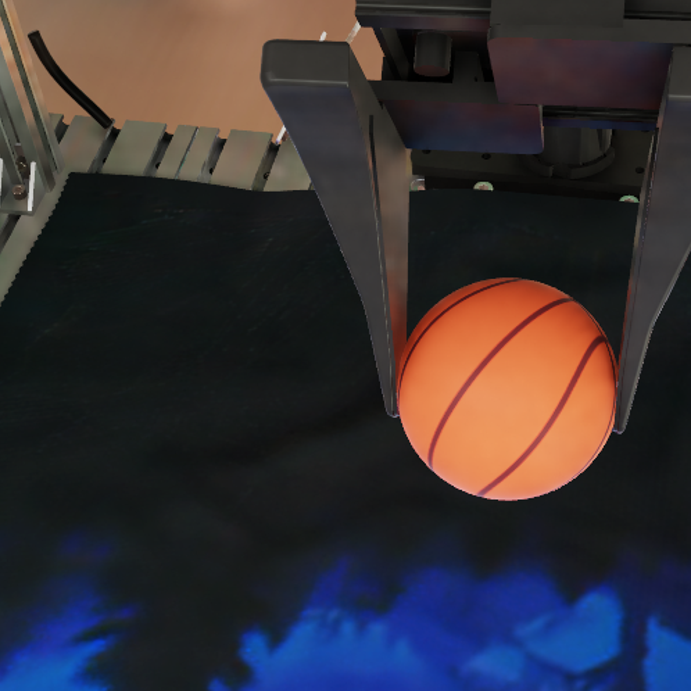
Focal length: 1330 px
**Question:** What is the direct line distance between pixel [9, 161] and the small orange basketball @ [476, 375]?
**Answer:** ~25.8in

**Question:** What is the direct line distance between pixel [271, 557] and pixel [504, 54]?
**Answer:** ~18.6in

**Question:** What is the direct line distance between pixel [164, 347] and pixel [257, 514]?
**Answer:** ~5.7in

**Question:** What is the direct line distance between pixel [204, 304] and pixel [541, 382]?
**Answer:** ~21.1in

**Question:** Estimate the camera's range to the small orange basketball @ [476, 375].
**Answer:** It's 13.7in away.

